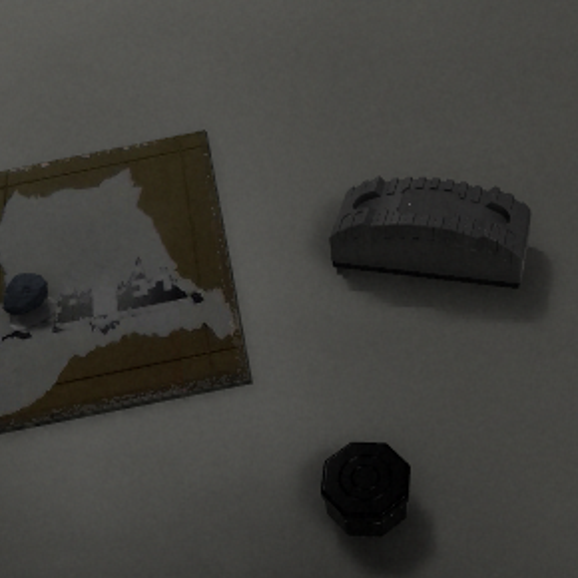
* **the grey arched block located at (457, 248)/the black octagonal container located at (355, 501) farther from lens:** grey arched block
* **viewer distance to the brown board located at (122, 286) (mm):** 667
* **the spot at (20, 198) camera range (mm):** 759
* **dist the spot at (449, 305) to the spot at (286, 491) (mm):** 186
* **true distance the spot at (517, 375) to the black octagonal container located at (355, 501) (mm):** 153
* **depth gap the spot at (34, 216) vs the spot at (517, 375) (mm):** 172
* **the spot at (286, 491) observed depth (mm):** 526
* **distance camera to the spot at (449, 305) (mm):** 617
